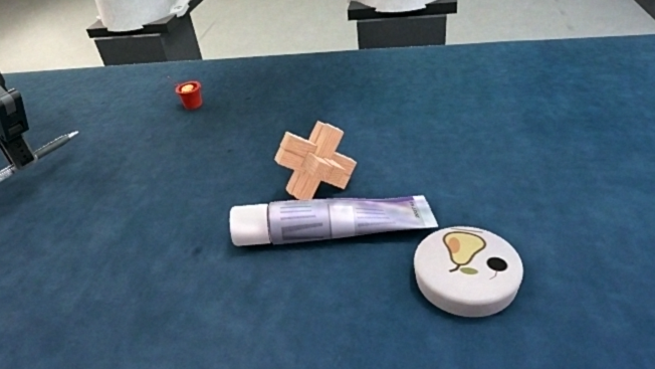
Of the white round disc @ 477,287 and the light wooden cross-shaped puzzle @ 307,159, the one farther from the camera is the light wooden cross-shaped puzzle.
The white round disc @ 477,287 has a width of 7.1 centimeters.
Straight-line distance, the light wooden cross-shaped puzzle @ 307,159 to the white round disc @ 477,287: 17.2 centimeters.
